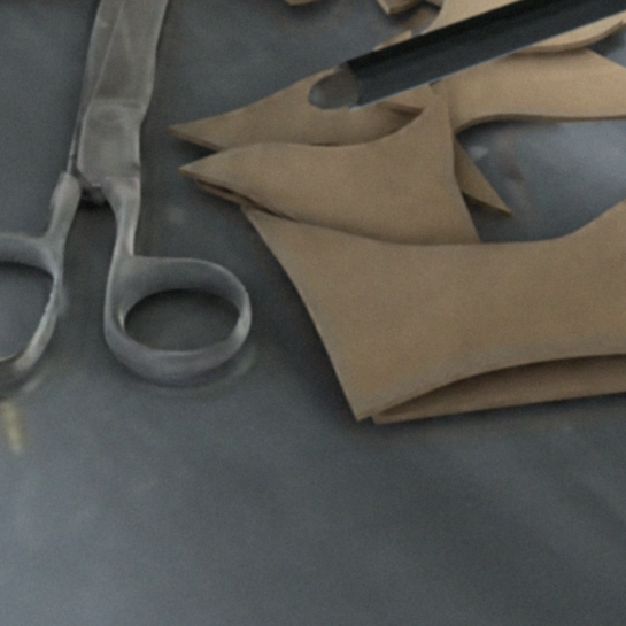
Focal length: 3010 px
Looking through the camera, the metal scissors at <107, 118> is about 63.8 centimeters away.
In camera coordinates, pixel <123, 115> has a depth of 64.0 centimeters.
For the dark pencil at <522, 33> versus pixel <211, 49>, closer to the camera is the dark pencil at <522, 33>.
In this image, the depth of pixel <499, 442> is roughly 55.1 centimeters.
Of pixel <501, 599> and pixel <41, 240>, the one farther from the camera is pixel <41, 240>.
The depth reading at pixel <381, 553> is 52.3 centimeters.
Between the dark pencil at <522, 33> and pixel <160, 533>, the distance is 10.7 centimeters.
